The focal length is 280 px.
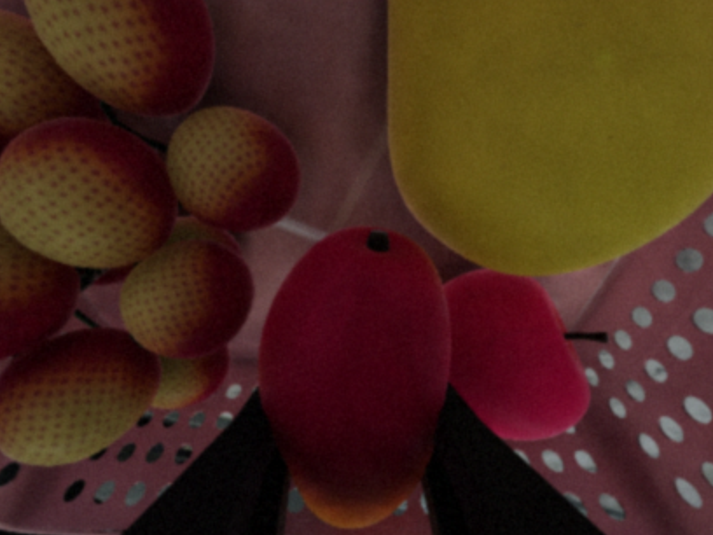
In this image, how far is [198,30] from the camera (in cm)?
6.0

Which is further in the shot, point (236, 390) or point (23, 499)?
point (236, 390)

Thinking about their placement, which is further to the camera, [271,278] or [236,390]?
[236,390]

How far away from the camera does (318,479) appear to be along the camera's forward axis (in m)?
0.07

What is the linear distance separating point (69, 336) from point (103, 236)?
3.7 centimetres

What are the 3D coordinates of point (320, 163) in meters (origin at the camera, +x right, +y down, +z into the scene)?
(-0.015, -0.039, 0.102)

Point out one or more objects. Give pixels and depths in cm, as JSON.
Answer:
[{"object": "yellow pear", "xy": [582, 65], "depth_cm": 4.1}, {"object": "red mango", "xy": [360, 326], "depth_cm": 4.7}]

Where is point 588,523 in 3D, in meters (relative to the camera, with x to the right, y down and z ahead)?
(0.035, 0.040, 0.046)

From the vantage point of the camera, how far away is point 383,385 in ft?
0.17

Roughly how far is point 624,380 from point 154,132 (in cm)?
22.1

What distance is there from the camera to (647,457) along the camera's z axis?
12.6 cm

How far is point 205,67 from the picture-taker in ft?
0.22

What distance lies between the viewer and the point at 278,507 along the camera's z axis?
0.243 feet

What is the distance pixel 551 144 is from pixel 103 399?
0.11 meters

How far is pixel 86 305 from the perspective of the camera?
0.461 ft

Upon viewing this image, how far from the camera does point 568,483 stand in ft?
0.42

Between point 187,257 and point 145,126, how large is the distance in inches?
2.36

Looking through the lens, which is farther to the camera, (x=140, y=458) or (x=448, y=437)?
(x=140, y=458)
